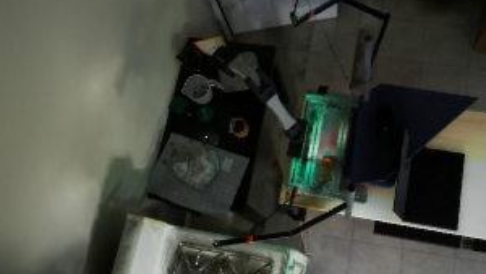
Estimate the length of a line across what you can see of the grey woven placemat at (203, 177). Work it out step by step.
True size ≈ 44.2 cm
Edge pixels: (157, 162), (237, 189)
Size in the image = √((237 - 157)² + (189 - 162)²) = 84 px
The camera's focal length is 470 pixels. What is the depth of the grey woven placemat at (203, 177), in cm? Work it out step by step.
Depth = focal length · true size / size in the image = 470 · 44.2 / 84 = 247.3 cm
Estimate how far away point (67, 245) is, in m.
1.768
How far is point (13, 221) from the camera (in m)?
1.470
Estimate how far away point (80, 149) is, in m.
1.770
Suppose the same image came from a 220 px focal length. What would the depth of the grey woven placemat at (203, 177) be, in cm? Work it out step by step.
Depth = focal length · true size / size in the image = 220 · 44.2 / 84 = 115.8 cm
